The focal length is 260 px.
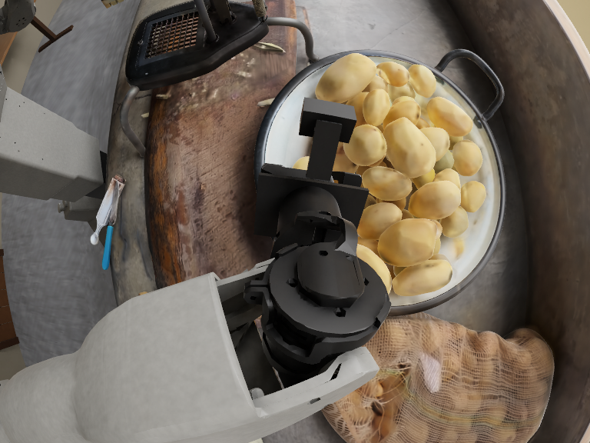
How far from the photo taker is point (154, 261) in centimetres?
44.5

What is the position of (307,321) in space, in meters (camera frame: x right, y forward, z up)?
(0.005, 0.103, -0.043)

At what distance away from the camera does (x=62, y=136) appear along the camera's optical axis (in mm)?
447

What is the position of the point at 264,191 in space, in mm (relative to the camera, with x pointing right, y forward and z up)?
(-28, 230, 28)

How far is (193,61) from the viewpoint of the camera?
315 mm

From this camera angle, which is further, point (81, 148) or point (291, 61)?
point (81, 148)

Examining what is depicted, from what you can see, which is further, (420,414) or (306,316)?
(420,414)

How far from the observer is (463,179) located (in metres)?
0.435

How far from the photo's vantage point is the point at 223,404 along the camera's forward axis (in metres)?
0.083

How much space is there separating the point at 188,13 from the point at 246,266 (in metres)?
0.467

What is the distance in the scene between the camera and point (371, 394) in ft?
1.251

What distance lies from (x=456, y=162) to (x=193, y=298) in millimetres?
461

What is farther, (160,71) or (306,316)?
(160,71)

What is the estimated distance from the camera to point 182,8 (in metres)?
0.319

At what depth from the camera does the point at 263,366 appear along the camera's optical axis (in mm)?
156

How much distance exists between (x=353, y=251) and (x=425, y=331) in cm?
37.6

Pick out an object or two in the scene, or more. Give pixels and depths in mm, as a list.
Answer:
- black fry cutter [222, 21]: 312 mm
- peeled potato [336, 83]: 356 mm

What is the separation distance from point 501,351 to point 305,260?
531mm
